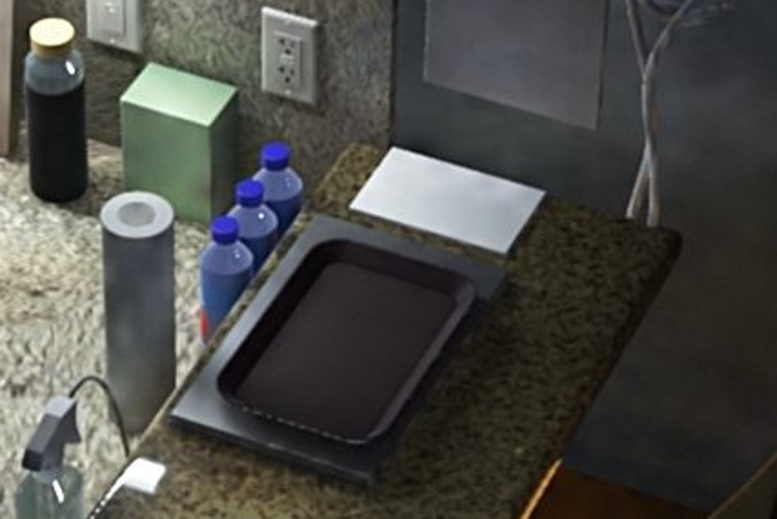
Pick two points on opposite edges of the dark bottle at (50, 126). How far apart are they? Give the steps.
Actual size ≈ 6.9 cm
Edge pixels: (27, 128), (87, 125)
Size in the image = √((87 − 27)² + (128 − 125)²) = 60 px
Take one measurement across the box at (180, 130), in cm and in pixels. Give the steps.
Actual size ≈ 16.9 cm
Edge pixels: (180, 71), (180, 216)
Size in the image = 216 − 71 = 145 px
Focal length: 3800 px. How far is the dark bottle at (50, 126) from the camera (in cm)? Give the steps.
Distance = focal length × actual size ÷ size in the image = 3800 × 6.9 ÷ 60 = 437.0 cm
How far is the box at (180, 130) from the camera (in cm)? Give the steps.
Distance = focal length × actual size ÷ size in the image = 3800 × 16.9 ÷ 145 = 442.9 cm
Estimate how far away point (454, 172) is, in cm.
428.8
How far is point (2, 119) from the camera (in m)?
4.471
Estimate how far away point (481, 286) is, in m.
4.131
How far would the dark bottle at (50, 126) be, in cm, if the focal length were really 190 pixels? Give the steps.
Distance = focal length × actual size ÷ size in the image = 190 × 6.9 ÷ 60 = 21.9 cm
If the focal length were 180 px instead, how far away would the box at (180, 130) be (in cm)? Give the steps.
Distance = focal length × actual size ÷ size in the image = 180 × 16.9 ÷ 145 = 21.0 cm
